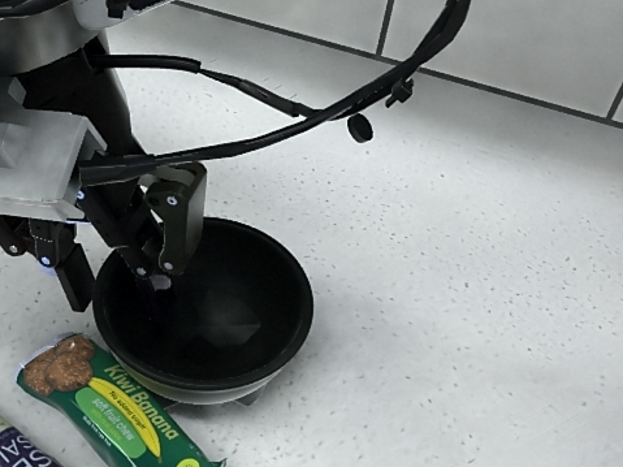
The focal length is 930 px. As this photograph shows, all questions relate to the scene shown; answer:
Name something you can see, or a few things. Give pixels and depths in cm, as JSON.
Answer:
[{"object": "green snack bar", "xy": [68, 368], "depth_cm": 52.6}]

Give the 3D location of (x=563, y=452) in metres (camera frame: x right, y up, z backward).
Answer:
(0.152, -0.132, -0.560)

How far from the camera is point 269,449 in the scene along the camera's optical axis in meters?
0.532

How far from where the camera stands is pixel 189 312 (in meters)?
0.571

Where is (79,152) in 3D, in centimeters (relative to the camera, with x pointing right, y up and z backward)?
(-8.7, 3.0, -35.1)

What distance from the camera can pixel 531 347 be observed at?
0.612m

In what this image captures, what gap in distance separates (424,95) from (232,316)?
0.305 meters

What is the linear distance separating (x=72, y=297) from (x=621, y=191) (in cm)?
43.6

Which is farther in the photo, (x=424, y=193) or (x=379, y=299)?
(x=424, y=193)

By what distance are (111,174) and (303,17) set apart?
48.0 cm

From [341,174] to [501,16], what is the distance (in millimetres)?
188

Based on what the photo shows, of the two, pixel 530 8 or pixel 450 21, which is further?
pixel 530 8

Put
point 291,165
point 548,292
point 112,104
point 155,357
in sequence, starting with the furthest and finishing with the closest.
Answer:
point 291,165 > point 548,292 > point 155,357 > point 112,104

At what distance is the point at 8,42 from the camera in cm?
37.8

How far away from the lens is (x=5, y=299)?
57.8 cm

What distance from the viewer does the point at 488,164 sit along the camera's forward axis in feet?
2.403

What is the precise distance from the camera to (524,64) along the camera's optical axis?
2.524ft

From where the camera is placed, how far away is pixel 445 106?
0.776 meters
